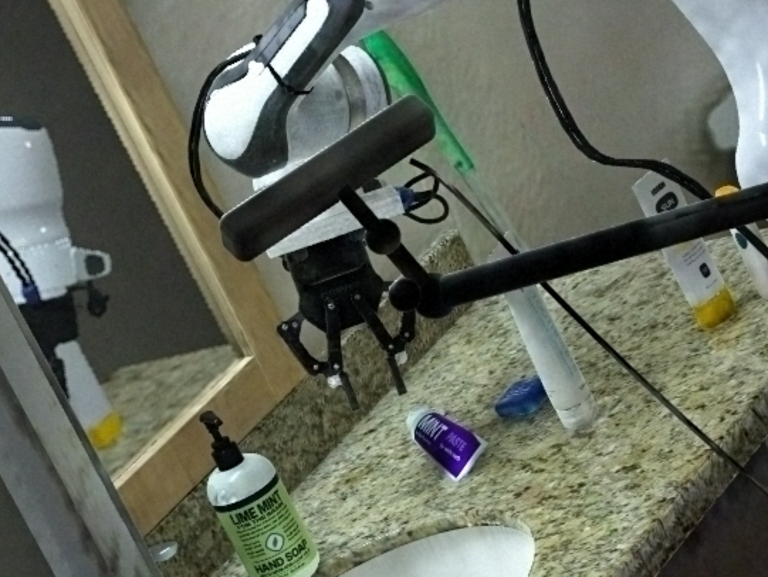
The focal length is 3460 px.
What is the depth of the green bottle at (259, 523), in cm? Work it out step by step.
Actual size ≈ 6.7 cm
Edge pixels: (230, 539), (294, 506)
Apparent size = sqrt((294 - 230)^2 + (539 - 506)^2) = 72 px
Distance from the camera = focal length * actual size / apparent size = 3460 * 6.7 / 72 = 322.0 cm
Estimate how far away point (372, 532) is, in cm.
326.4
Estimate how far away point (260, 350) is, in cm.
345.7
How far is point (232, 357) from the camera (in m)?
3.44
